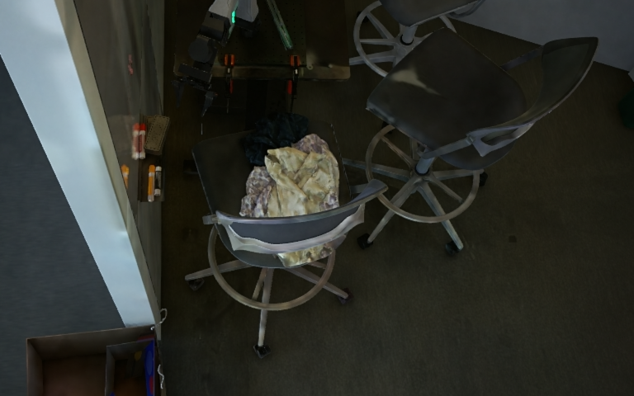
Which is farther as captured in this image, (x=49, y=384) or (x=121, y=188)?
(x=49, y=384)

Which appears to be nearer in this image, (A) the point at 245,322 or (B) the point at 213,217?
(B) the point at 213,217

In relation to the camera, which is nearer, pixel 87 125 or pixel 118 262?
pixel 87 125

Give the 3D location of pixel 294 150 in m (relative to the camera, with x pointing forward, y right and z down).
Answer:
(2.309, -0.075, -0.156)

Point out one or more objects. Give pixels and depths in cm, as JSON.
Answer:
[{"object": "swivel chair", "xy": [255, 242], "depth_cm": 208.8}, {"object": "eraser", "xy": [153, 140], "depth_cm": 214.6}, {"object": "patterned cloth", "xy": [264, 186], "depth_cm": 232.5}, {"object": "cream cloth", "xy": [293, 181], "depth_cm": 231.0}, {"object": "dark navy cloth", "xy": [279, 130], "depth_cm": 241.7}]

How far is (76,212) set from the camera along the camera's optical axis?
5.619ft

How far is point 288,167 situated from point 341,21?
613 millimetres

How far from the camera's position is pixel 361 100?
345.3 centimetres

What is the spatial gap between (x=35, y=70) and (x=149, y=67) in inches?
57.12

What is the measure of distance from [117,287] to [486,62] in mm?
1543

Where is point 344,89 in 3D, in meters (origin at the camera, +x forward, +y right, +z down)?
(3.468, 0.137, -0.536)

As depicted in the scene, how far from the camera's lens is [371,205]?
320.9cm

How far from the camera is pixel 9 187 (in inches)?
119.60

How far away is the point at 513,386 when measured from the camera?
292.0cm

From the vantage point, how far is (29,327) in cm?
279.3

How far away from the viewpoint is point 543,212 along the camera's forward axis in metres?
3.299

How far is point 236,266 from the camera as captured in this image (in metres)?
2.845

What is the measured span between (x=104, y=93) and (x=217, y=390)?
160.5 cm
